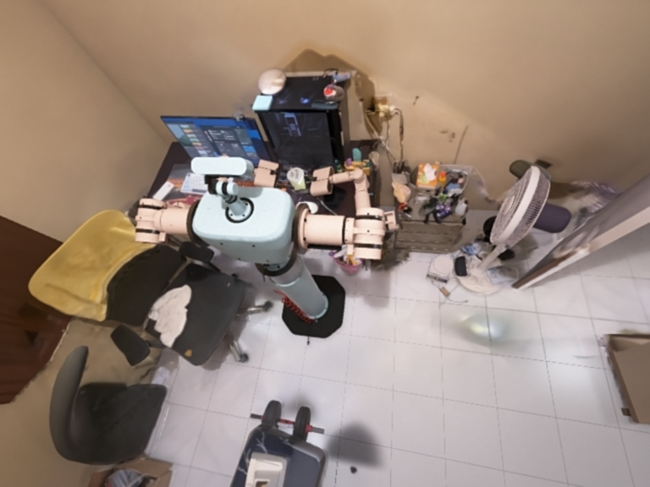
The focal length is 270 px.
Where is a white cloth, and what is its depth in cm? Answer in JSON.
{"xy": [171, 304], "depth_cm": 163.8}
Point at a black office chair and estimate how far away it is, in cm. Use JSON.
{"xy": [131, 304], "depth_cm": 149.0}
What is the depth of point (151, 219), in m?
0.942
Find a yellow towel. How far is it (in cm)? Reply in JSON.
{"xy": [68, 275], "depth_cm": 118.7}
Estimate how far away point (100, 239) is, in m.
1.251
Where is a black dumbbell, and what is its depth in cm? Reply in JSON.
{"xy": [275, 413], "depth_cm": 162.6}
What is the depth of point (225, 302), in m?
1.622
